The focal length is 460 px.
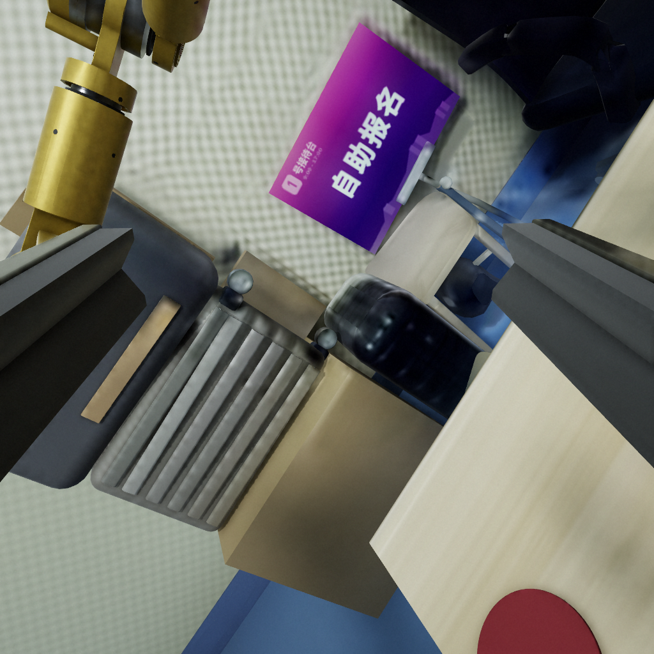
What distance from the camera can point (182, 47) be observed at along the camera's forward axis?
434 millimetres

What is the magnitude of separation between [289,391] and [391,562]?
0.790 m

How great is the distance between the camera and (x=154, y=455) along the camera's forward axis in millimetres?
1101

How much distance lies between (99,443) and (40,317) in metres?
1.154

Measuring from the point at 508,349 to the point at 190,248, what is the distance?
0.793 meters

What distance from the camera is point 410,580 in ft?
1.392

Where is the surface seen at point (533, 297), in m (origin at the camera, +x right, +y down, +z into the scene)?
(0.046, -0.007, 0.103)

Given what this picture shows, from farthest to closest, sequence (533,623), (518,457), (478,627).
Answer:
1. (518,457)
2. (478,627)
3. (533,623)

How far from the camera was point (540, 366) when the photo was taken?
0.437 meters

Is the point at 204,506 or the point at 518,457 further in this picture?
the point at 204,506

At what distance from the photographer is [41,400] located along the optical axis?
0.238 ft

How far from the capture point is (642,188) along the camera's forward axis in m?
0.455

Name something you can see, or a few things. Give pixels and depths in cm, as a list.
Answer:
- silver suitcase (186, 415): 112.6 cm

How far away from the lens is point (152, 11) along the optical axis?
0.350 m

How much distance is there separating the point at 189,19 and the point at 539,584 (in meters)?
0.499

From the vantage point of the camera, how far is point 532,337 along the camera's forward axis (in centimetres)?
9.8

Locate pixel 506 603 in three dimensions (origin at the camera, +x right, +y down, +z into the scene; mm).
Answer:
(135, 207, 343)

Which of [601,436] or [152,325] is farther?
[152,325]
